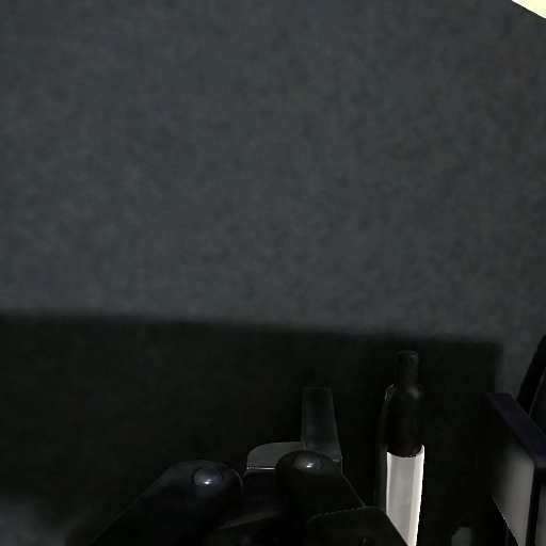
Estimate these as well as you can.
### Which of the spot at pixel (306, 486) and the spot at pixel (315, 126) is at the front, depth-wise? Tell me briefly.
The nearer one is the spot at pixel (306, 486).

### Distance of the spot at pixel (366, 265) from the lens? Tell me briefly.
The camera is 6.5 inches from the spot at pixel (366, 265).

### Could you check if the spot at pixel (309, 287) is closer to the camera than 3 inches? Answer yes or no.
No

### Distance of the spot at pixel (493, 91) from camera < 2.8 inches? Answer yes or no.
No

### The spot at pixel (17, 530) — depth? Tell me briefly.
Roughly 6.1 inches.

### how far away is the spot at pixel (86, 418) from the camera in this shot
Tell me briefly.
6.0 inches.

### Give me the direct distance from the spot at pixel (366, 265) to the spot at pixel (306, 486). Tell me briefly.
2.7 inches or so.

